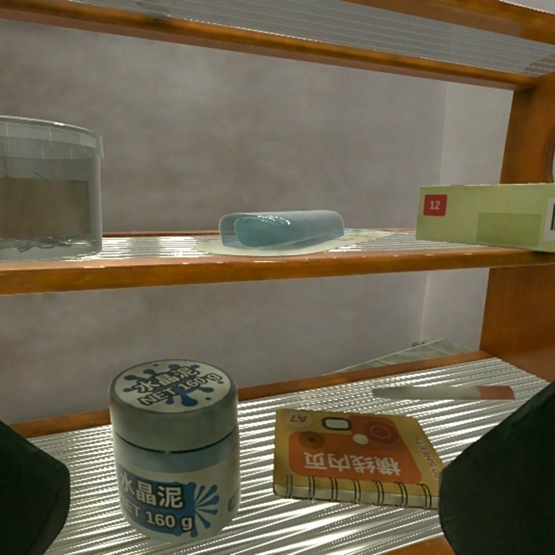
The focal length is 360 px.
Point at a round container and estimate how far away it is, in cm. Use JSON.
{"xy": [34, 202], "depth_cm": 13.4}
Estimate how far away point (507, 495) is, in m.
0.060
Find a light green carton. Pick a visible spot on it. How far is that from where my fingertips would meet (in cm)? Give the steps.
Where the fingertips would meet: pixel (258, 457), depth ~ 8.6 cm
Light green carton: pixel (519, 211), depth ~ 18.9 cm
Forward = object depth - fingertip depth = 18.9 - 8.6 = 10.3 cm
Right of the fingertips ~ 13.2 cm
Down from the fingertips ~ -7.9 cm
Distance = sqrt(forward**2 + right**2 + down**2) = sqrt(10.3**2 + 13.2**2 + (-7.9)**2) = 18.5 cm
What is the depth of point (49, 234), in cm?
13.9
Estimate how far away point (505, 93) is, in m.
0.429
